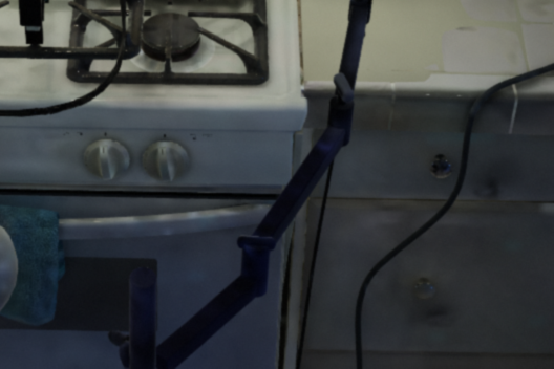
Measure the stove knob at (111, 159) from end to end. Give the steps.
Real size ≈ 5.8 cm
Opposite edges: (83, 159), (129, 159)
Size in the image = 129 − 83 = 46 px
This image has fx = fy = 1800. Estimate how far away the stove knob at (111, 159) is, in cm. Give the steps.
Distance from the camera = focal length × real size ÷ size in the image = 1800 × 5.8 ÷ 46 = 227.0 cm
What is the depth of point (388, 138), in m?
2.38
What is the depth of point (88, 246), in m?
2.41
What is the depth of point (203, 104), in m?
2.28
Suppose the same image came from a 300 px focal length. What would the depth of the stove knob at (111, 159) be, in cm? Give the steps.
Distance from the camera = focal length × real size ÷ size in the image = 300 × 5.8 ÷ 46 = 37.8 cm
